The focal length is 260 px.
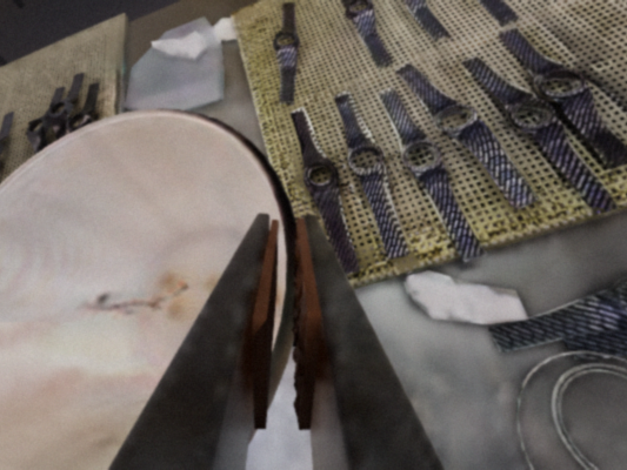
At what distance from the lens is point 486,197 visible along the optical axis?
25.1 cm

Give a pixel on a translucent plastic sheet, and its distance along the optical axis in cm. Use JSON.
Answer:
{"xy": [164, 81], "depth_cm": 40.3}

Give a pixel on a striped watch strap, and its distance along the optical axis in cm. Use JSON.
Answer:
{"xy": [521, 48], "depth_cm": 30.2}

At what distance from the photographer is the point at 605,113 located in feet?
0.87

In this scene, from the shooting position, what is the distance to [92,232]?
136mm

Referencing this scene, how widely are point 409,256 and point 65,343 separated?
9.63 inches

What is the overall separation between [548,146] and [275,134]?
275 mm

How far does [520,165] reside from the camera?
0.26 m

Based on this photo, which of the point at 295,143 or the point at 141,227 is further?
the point at 295,143

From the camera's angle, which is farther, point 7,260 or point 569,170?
point 569,170

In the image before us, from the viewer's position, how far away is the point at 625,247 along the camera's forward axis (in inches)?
9.12

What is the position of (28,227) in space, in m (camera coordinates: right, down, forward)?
(-0.134, -0.004, 0.114)

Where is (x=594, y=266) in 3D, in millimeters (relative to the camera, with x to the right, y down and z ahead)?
(231, 26, 230)

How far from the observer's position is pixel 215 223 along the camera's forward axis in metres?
0.16

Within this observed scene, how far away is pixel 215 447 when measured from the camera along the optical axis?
2.1 centimetres

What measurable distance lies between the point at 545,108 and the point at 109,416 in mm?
407

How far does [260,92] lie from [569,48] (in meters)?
0.36

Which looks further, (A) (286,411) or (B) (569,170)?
(B) (569,170)

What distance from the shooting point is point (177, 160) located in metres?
0.13

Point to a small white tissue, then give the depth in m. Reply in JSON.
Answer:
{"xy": [472, 308], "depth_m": 0.222}
